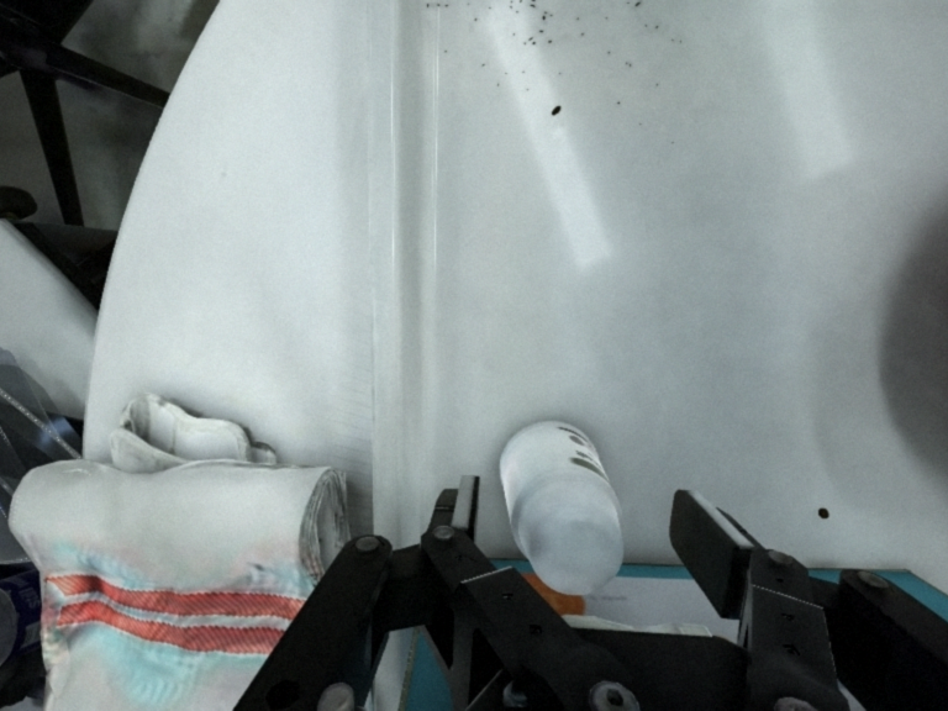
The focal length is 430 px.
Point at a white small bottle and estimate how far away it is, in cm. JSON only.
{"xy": [563, 493], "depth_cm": 14.2}
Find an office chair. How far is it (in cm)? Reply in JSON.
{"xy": [35, 27], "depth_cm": 72.9}
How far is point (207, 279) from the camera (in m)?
0.200
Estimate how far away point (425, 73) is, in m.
0.179
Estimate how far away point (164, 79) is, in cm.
89.7
